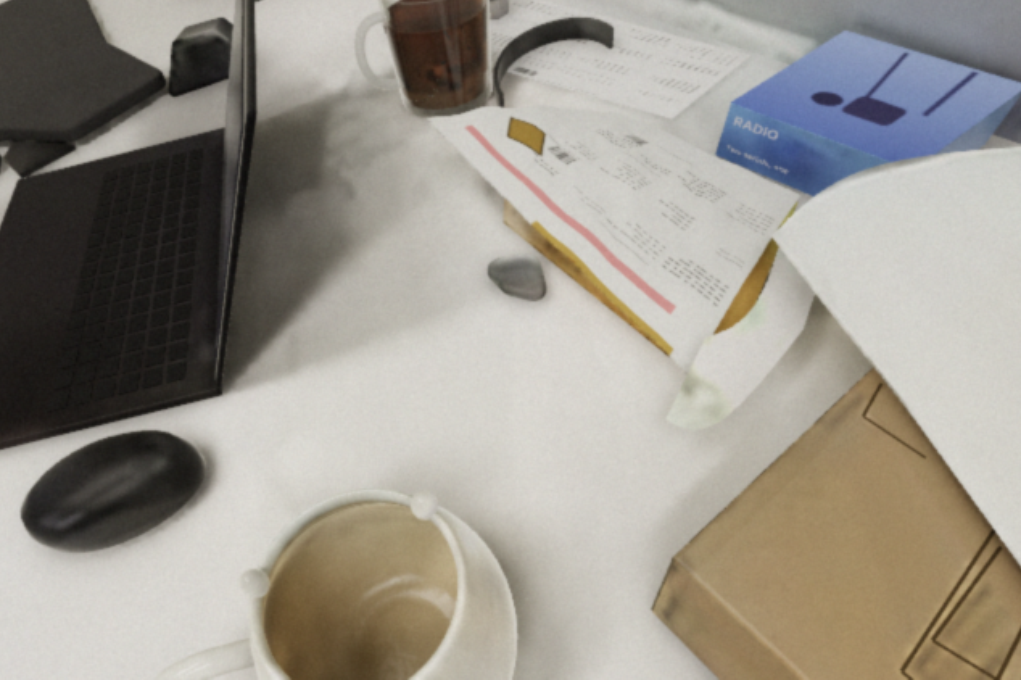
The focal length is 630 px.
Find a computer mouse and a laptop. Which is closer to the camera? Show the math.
Computer mouse: pixel (107, 498), depth ≈ 36.4 cm
Laptop: pixel (52, 302), depth ≈ 52.1 cm
Comparison: 36.4 < 52.1
Answer: computer mouse
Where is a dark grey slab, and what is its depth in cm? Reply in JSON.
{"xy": [66, 66], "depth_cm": 76.3}
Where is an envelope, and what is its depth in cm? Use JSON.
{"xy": [672, 282], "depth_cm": 39.4}
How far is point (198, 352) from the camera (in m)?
0.460
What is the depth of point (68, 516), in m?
0.362
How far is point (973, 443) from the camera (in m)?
0.252
